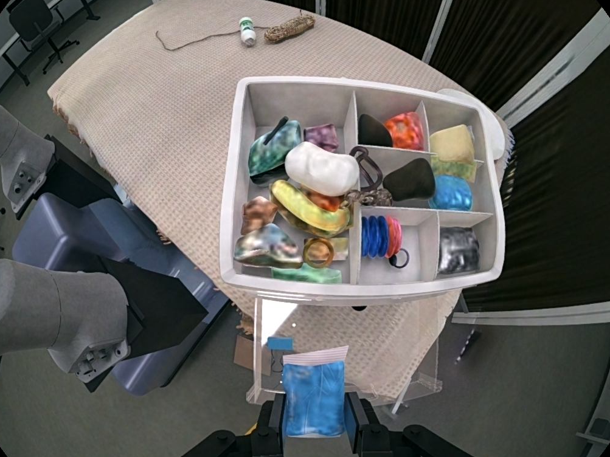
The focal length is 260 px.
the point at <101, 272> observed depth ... 34.8 centimetres
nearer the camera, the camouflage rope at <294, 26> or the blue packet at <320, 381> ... the blue packet
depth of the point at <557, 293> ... 47.0 centimetres
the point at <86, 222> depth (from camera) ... 47.5 centimetres
